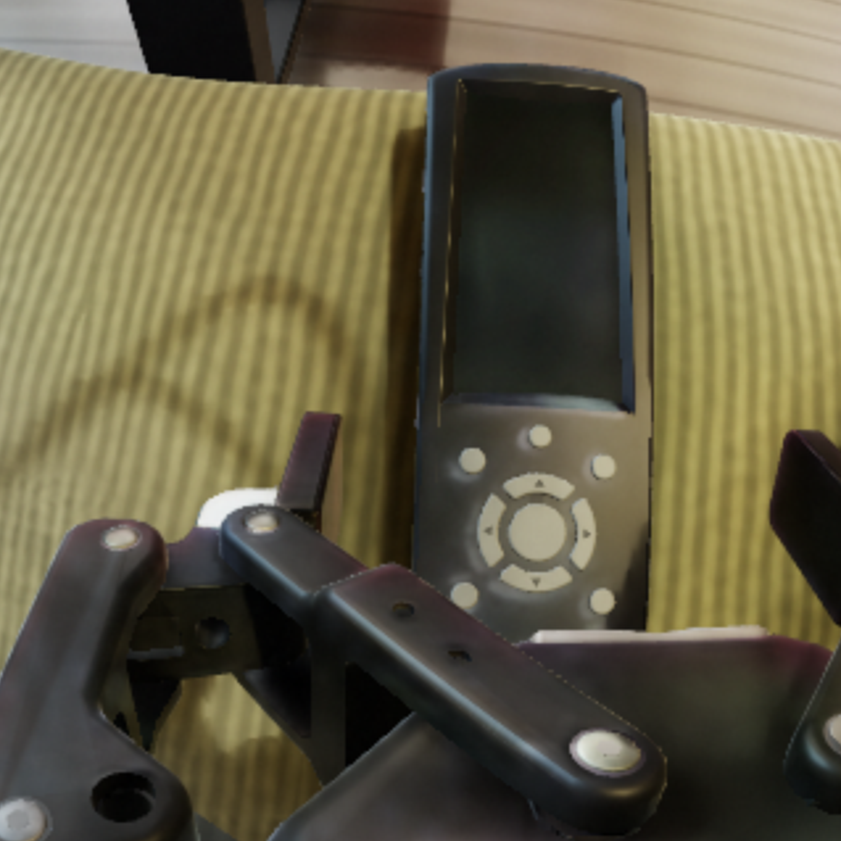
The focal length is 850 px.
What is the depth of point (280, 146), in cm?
24.6
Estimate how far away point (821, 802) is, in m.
0.066
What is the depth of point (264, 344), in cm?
22.3
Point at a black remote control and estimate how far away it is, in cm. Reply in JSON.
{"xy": [515, 394], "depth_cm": 19.9}
